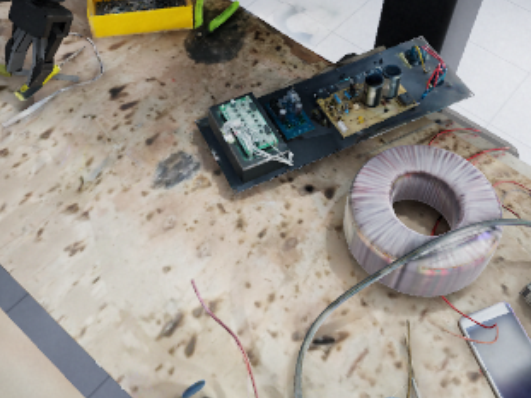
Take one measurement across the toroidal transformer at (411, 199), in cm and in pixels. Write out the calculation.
Physical span: about 20.7 cm
Edges: (343, 225), (481, 173)
Apparent span = sqrt((481 - 343)^2 + (225 - 173)^2) = 147 px
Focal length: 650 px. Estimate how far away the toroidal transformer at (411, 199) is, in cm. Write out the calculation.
Distance from the camera = focal length * physical span / apparent span = 650 * 20.7 / 147 = 91.5 cm
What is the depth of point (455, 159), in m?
0.927
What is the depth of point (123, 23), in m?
1.155
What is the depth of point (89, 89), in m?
1.100
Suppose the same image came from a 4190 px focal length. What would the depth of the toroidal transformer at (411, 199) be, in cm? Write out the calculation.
Distance from the camera = focal length * physical span / apparent span = 4190 * 20.7 / 147 = 590.0 cm
